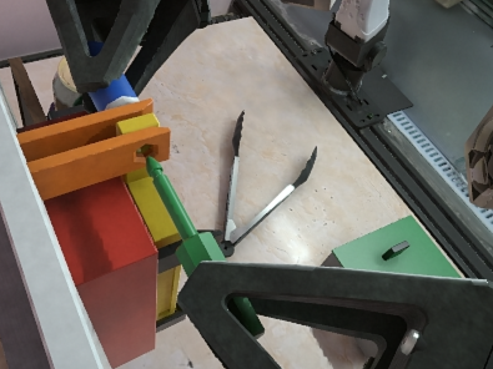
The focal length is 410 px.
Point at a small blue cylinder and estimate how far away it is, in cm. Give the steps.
Pixel: (105, 100)
Edge pixels: (95, 107), (131, 87)
Apparent size = sqrt((131 - 95)^2 + (107 - 87)^2) = 41 px
True size: about 1.7 cm
Distance = focal length * true size / apparent size = 410 * 1.7 / 41 = 17.0 cm
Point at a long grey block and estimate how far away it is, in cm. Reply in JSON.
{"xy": [63, 302], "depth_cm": 11.6}
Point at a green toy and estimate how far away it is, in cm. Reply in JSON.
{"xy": [195, 248], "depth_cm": 13.6}
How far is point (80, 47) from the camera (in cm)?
17.1
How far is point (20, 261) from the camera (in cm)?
12.1
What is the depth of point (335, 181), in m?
0.657
